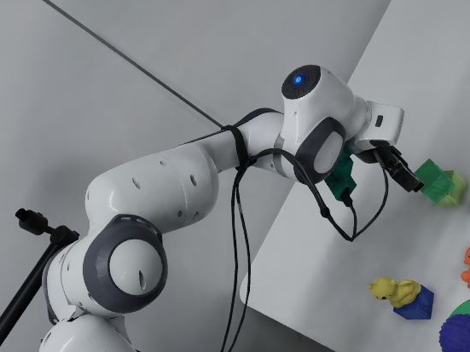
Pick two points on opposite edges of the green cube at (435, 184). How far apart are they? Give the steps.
Actual span ~ 7.4 cm
Opposite edges: (419, 167), (445, 195)
Span in the image = sqrt((445 - 419)**2 + (195 - 167)**2) = 38 px
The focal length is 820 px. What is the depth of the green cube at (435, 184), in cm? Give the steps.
Distance from the camera = focal length * actual span / span in the image = 820 * 7.4 / 38 = 159.7 cm
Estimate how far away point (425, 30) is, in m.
1.892
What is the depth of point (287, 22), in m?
1.799
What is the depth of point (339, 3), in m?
1.892
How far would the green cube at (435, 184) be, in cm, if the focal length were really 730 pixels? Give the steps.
Distance from the camera = focal length * actual span / span in the image = 730 * 7.4 / 38 = 142.2 cm
